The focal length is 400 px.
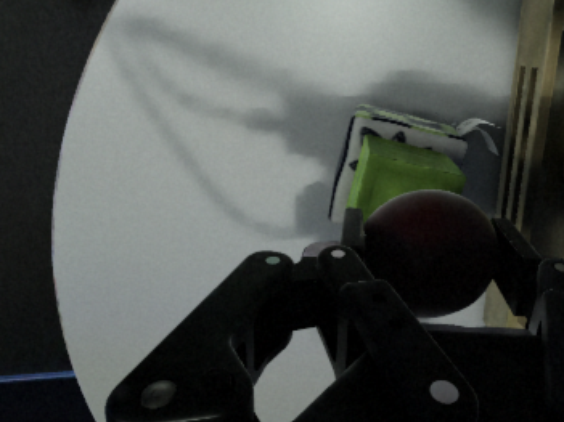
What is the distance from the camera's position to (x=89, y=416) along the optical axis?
4.343 feet

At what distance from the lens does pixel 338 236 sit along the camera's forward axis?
361 mm

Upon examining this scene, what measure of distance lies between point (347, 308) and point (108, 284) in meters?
0.364

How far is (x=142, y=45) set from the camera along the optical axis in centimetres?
32.9

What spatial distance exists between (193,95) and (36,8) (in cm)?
97.8

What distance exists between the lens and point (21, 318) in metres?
1.448

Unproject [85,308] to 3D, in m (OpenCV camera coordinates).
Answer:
(-0.168, 0.087, 0.432)

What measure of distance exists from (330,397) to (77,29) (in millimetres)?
1213

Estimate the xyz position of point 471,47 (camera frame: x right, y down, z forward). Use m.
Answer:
(0.151, -0.129, 0.281)

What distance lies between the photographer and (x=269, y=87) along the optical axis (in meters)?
0.323

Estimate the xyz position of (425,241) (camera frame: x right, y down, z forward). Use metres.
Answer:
(0.050, 0.010, 0.129)

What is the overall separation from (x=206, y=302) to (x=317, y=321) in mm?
36

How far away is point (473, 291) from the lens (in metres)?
0.132

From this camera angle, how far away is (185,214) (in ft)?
1.239

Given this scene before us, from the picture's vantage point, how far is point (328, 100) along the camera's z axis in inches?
12.51

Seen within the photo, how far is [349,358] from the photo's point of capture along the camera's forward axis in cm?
10.0

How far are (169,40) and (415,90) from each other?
0.193 m
